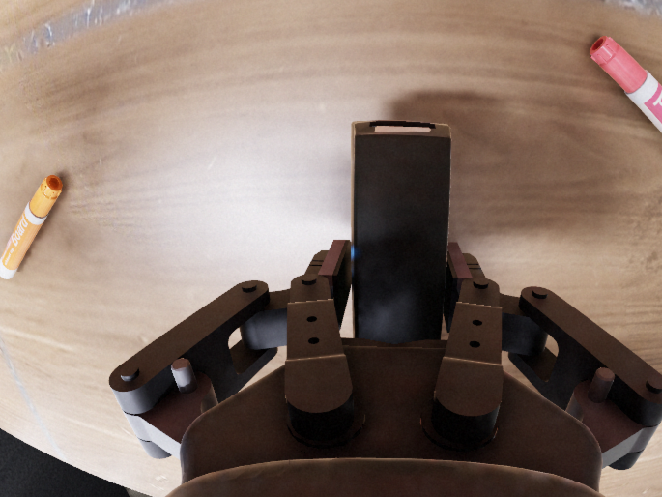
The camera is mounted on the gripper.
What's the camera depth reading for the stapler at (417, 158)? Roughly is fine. 0.11 meters
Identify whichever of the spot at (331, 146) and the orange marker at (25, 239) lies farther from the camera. the orange marker at (25, 239)
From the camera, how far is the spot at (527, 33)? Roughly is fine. 0.14 meters
